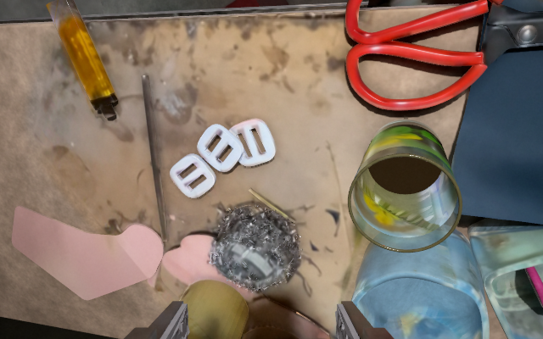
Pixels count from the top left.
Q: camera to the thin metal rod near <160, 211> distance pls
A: 16.1 inches
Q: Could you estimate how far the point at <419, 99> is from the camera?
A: 11.7 inches
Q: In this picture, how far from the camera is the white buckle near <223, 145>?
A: 14.0 inches
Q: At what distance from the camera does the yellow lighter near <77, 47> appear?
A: 13.8 inches
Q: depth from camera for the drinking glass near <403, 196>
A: 12.6 inches
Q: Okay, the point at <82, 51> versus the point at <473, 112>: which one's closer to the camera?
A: the point at <473, 112>
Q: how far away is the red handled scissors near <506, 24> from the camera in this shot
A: 10.4 inches
